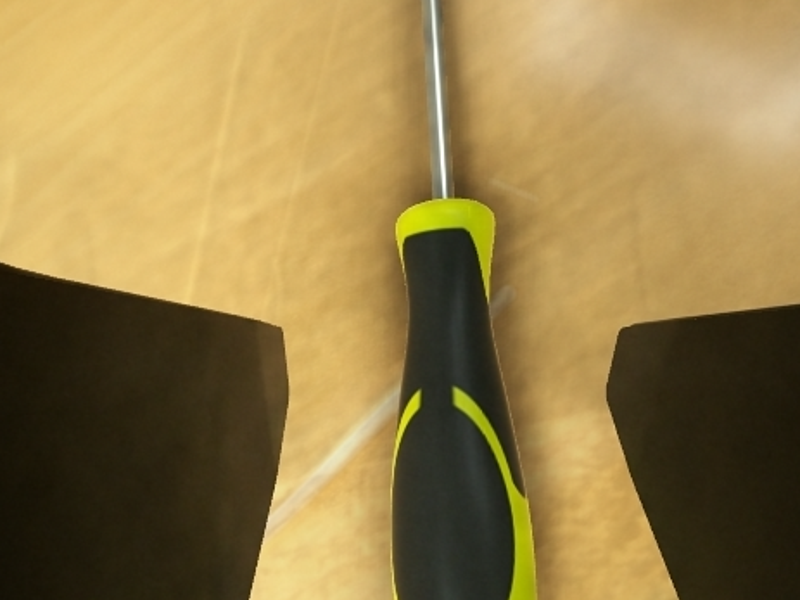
**Question:** Does the point at [605, 223] appear on the left or right relative to the tool tip? Reply in plain English.
**Answer:** From what I can see, right.

**Question:** hmm, the point at [322, 114]... left of my hand or right? Reply in plain English.
**Answer:** Easy: left.

**Question:** Give the along-axis distance from the fingertip plane to the point at [605, 223]. (in inches) Roughly is fine. Reply in plain English.
**Answer:** The point at [605, 223] is 3 inches ahead.

**Question:** How far must the end effector move forward until its tips are level with the point at [322, 114]? (in inches) Roughly is fine. Reply in plain English.
**Answer:** The point at [322, 114]: 3 inches.

